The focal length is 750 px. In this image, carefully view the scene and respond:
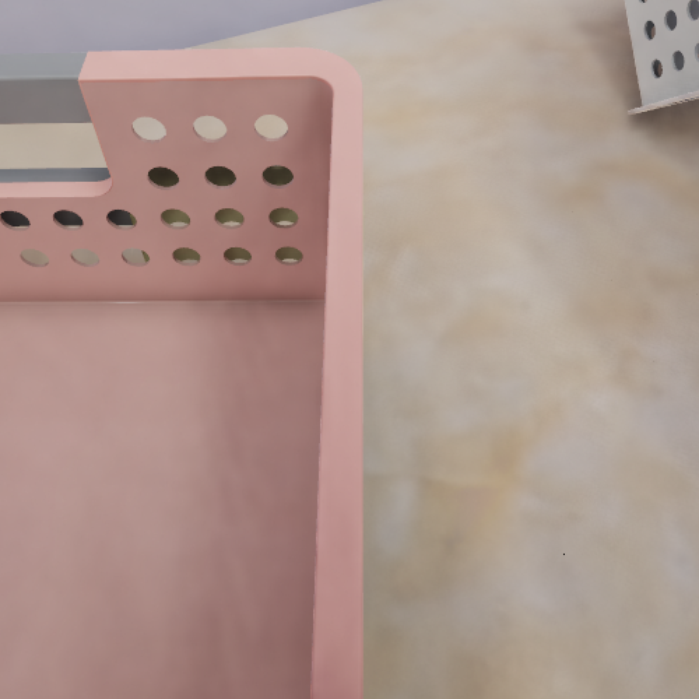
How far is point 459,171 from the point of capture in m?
0.31

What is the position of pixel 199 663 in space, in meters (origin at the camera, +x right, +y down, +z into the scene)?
(-0.034, 0.069, 0.181)

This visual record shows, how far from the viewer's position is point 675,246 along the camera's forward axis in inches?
11.44

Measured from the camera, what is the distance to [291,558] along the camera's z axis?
192 mm

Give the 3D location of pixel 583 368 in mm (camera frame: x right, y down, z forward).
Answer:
(81, 5, 265)

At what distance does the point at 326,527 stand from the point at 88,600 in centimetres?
10.3

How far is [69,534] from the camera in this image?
0.643 ft

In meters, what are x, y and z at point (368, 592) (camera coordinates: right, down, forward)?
(0.005, 0.068, 0.230)

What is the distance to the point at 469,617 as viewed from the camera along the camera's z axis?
226 mm

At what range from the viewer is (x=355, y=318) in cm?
12.7

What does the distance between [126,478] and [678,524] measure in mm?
162

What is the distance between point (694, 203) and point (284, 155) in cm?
19.8

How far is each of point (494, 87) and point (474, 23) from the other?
51mm

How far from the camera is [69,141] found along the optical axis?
329mm

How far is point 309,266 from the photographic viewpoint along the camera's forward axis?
21.6 centimetres

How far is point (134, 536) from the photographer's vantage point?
7.70 inches
